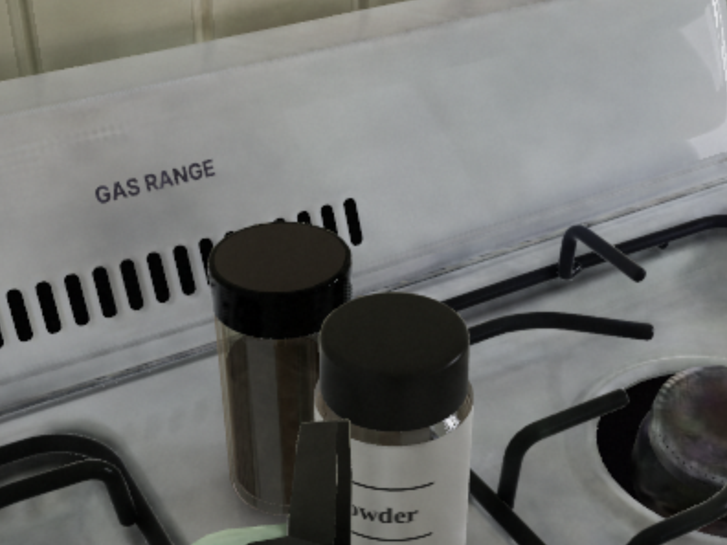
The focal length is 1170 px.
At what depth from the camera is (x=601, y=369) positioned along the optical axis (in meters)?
0.506

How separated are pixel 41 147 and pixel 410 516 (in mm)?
211

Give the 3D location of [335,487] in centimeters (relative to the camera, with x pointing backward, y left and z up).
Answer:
(-14.0, 0.3, -2.6)

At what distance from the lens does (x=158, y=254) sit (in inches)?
18.02

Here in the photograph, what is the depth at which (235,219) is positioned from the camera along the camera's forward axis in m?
0.471

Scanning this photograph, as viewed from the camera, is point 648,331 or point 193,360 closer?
point 648,331

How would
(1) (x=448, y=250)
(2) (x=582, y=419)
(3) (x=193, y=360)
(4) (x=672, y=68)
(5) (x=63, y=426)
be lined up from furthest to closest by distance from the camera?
(4) (x=672, y=68)
(1) (x=448, y=250)
(3) (x=193, y=360)
(5) (x=63, y=426)
(2) (x=582, y=419)

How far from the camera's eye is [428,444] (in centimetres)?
29.9

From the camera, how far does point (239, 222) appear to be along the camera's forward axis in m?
0.472

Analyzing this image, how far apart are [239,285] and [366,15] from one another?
7.91 inches

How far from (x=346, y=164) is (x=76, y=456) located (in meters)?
0.161

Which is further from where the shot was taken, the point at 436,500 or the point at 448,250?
the point at 448,250

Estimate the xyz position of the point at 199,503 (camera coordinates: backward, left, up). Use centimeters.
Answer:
(-40.2, 5.7, -8.0)

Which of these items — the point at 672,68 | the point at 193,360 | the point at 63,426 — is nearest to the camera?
the point at 63,426

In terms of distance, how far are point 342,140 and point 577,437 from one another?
0.155m

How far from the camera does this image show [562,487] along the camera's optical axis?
0.443 metres

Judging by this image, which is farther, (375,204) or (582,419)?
(375,204)

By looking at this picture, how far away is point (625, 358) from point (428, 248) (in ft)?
0.325

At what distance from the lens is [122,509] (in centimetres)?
39.1

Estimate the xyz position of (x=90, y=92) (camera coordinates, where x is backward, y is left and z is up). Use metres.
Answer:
(-0.444, 0.102, 0.067)

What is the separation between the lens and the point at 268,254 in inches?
14.40

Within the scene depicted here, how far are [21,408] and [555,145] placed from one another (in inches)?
10.25

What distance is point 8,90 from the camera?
1.458 feet
